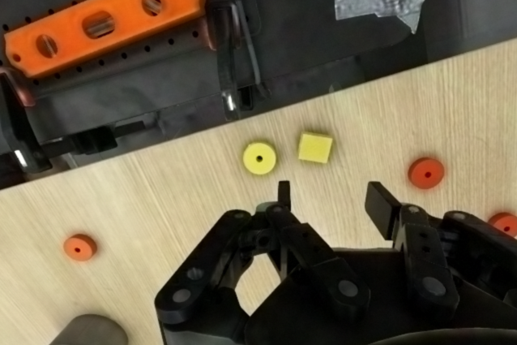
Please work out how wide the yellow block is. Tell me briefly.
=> roughly 3.3 centimetres
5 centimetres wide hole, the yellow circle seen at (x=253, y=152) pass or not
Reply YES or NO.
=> YES
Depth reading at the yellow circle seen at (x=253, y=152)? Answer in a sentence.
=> Its depth is about 27.2 centimetres.
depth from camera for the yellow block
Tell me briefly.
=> Approximately 26.4 centimetres.
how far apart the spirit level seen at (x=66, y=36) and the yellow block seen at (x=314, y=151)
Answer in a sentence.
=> It comes to 25.7 centimetres.
